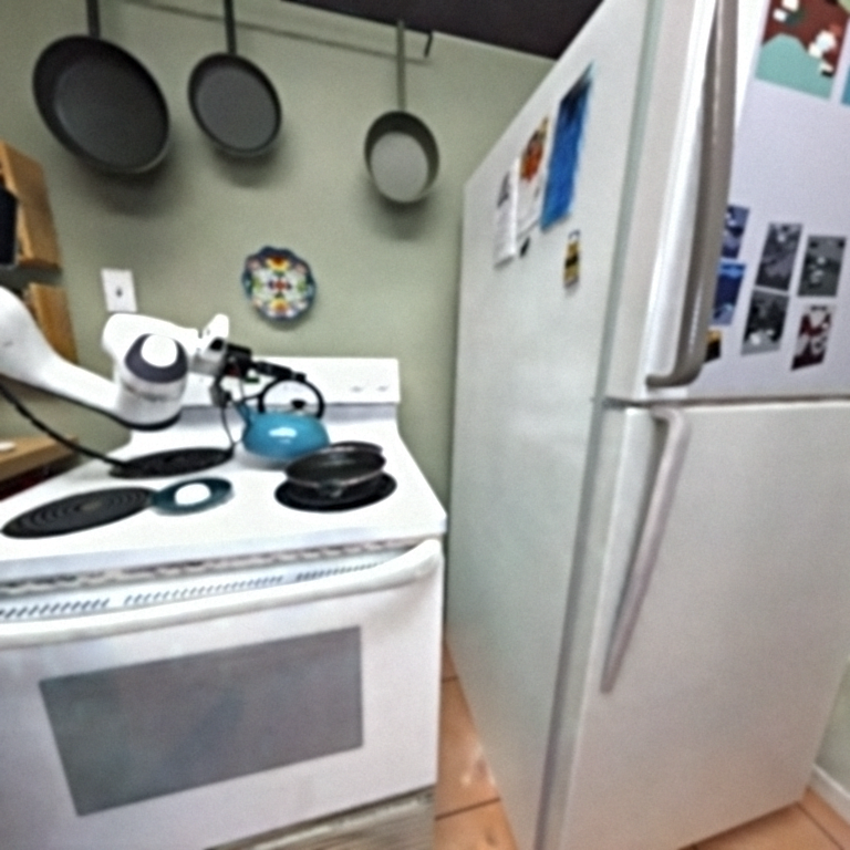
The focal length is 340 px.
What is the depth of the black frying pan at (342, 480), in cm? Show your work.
True size ~ 19.5 cm
Edge pixels: (283, 472), (382, 472)
Apparent size = 382 - 283 = 99 px
Distance from the camera = focal length * true size / apparent size = 340 * 19.5 / 99 = 67.0 cm
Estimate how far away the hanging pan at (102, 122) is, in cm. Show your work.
True size ~ 28.0 cm
Edge pixels: (50, 133), (144, 64)
Apparent size = sqrt((144 - 50)**2 + (133 - 64)**2) = 117 px
Distance from the camera = focal length * true size / apparent size = 340 * 28.0 / 117 = 81.4 cm
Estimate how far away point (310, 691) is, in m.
0.596
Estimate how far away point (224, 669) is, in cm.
55.0
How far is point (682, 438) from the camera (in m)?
0.445
